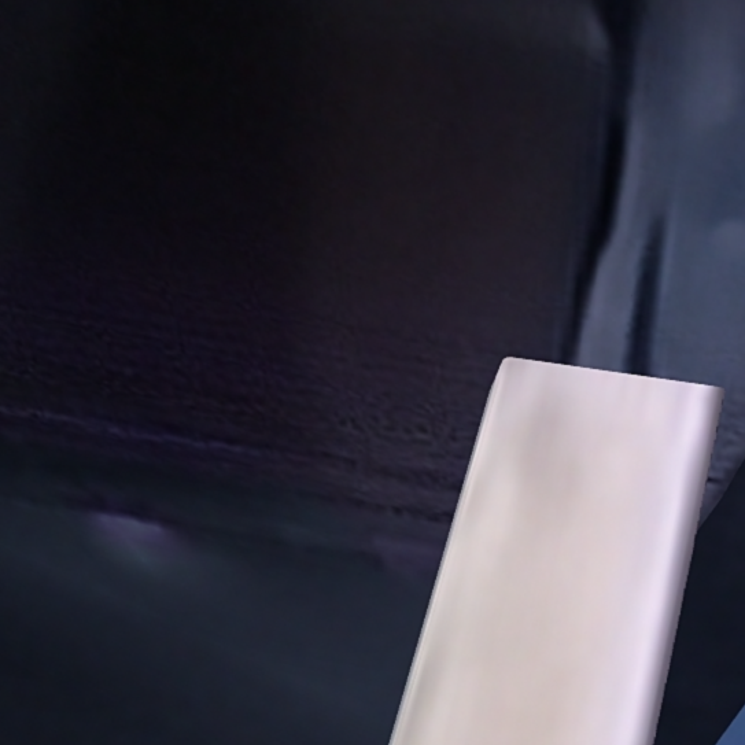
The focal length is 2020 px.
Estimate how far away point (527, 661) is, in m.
0.22
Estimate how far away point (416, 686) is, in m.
0.22
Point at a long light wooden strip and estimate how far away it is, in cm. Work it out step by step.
Location: (500, 633)
Edges: (445, 546), (682, 594)
Size in pixels = √((682 - 445)² + (594 - 546)²) = 242 px
Physical size ≈ 2.7 cm
Depth = focal length · physical size / size in pixels = 2020 · 2.7 / 242 = 22.5 cm
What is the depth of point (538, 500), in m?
0.23
